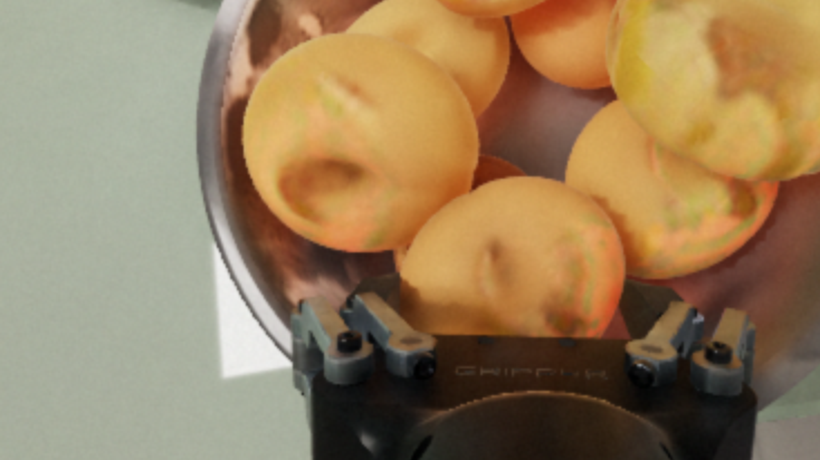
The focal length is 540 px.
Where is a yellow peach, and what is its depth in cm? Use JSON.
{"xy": [369, 141], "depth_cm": 18.2}
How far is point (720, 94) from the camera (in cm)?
16.3
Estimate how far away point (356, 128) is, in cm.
18.0
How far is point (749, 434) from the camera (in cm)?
10.8
